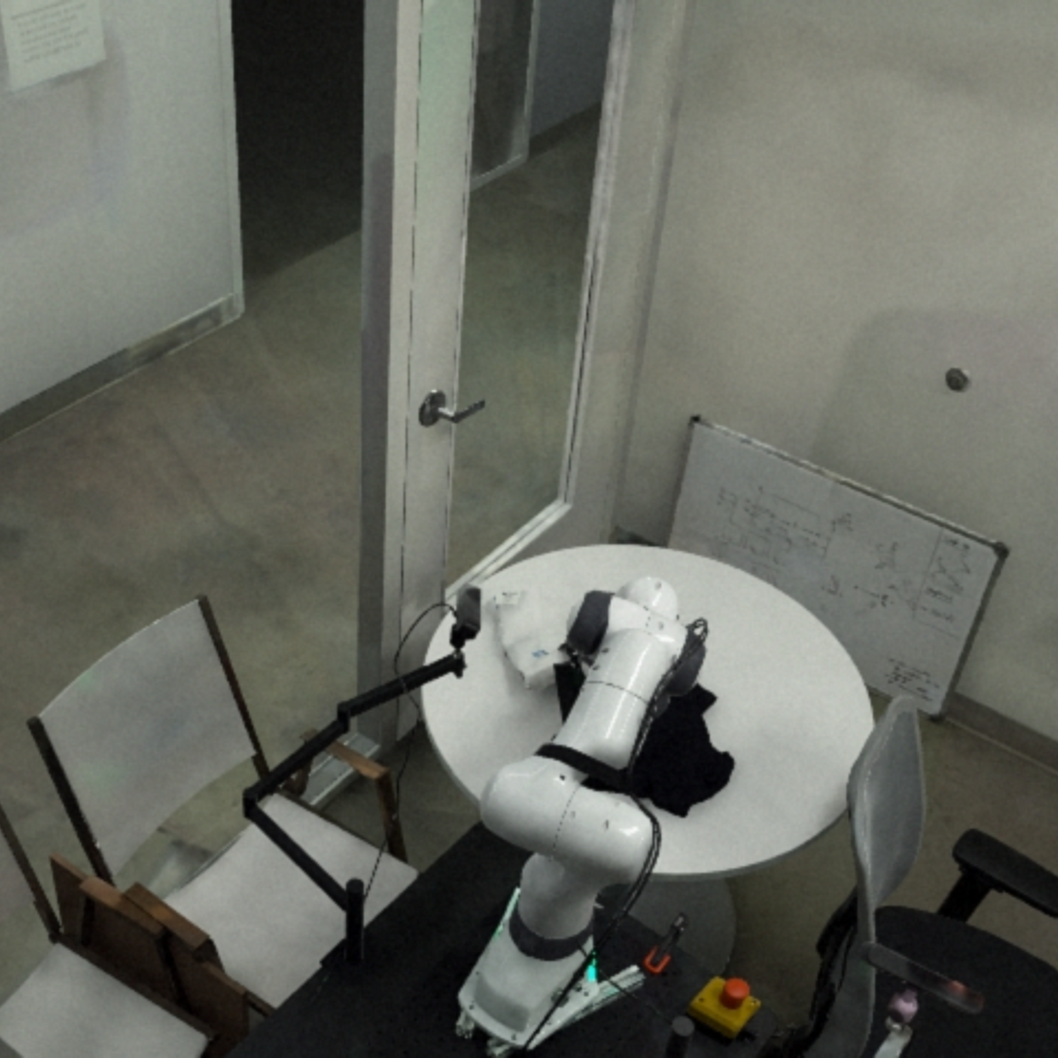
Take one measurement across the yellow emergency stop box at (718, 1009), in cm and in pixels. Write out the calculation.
Physical span ≈ 11.2 cm
Edges: (696, 997), (760, 1034)
Apparent span = √((760 − 696)² + (1034 − 997)²) = 74 px
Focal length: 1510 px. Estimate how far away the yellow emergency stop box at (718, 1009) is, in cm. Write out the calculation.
Depth = focal length × physical span / apparent span = 1510 × 11.2 / 74 = 228.5 cm
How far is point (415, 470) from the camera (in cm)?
329.2
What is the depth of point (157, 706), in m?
2.885
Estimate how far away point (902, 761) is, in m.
2.683
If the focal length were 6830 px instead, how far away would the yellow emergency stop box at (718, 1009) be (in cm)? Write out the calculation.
Depth = focal length × physical span / apparent span = 6830 × 11.2 / 74 = 1033.7 cm
